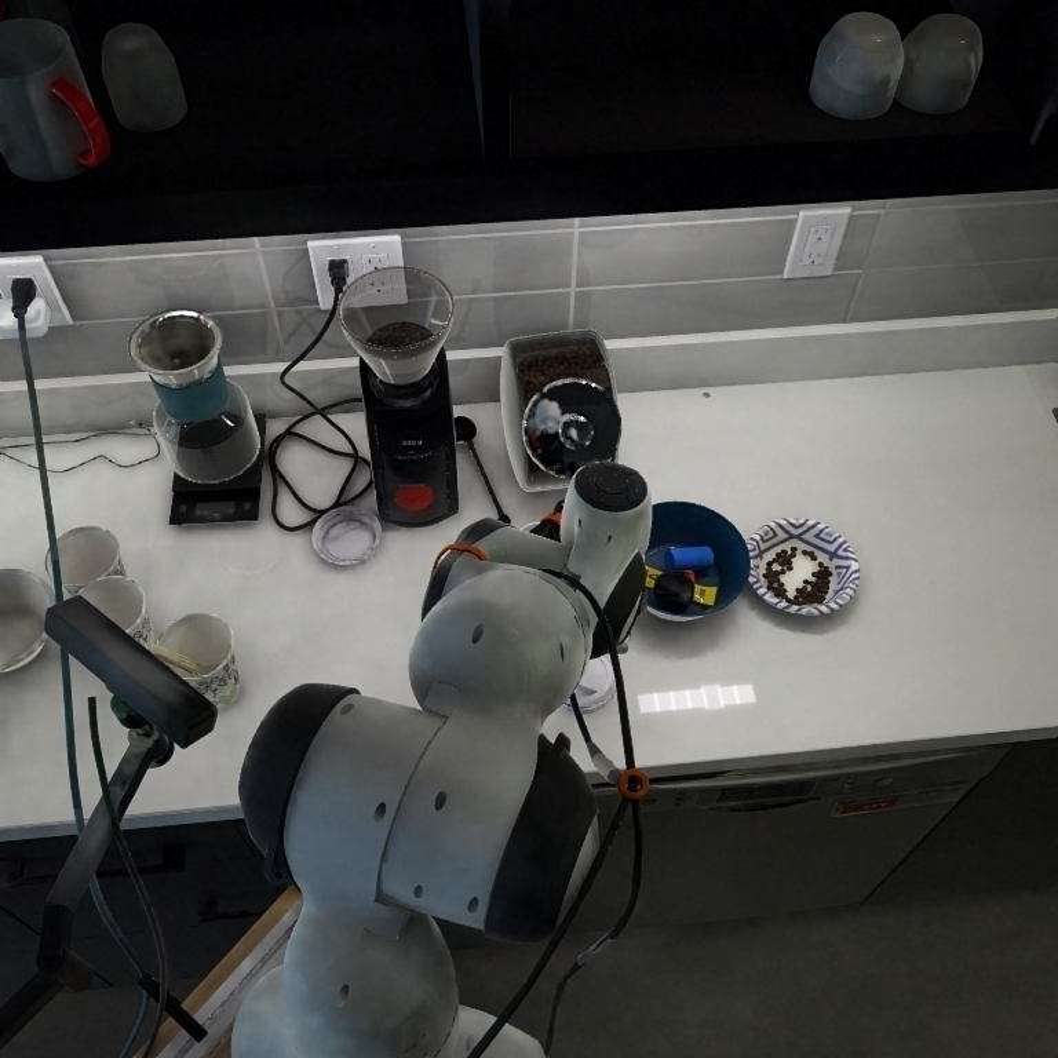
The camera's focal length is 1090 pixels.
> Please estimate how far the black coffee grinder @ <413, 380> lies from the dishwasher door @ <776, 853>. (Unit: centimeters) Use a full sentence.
A straight line from the black coffee grinder @ <413, 380> to the dishwasher door @ <776, 853> would be 89 cm long.
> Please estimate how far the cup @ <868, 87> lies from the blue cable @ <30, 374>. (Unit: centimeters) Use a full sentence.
A straight line from the cup @ <868, 87> to the blue cable @ <30, 374> would be 98 cm long.
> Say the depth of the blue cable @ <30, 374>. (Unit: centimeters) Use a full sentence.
The camera is separated from the blue cable @ <30, 374> by 130 cm.
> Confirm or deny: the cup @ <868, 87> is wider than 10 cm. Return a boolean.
false
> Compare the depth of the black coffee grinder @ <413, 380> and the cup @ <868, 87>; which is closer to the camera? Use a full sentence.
Measured from the camera, the closer of the black coffee grinder @ <413, 380> and the cup @ <868, 87> is the cup.
